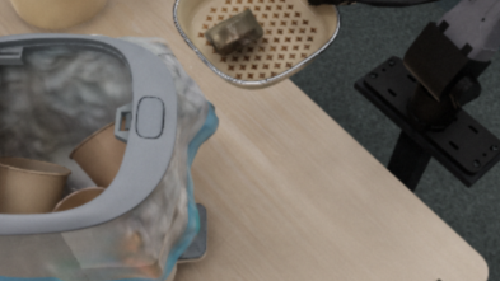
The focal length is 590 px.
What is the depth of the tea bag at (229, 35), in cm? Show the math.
Actual size ≈ 5.0 cm
Edges: (211, 45), (258, 22)
Apparent size = √((258 − 211)² + (45 − 22)²) = 52 px
Depth = focal length × actual size / apparent size = 590 × 5.0 / 52 = 56.7 cm
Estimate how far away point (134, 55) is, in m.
0.507
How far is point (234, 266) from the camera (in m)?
0.673
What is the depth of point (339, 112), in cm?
160.9
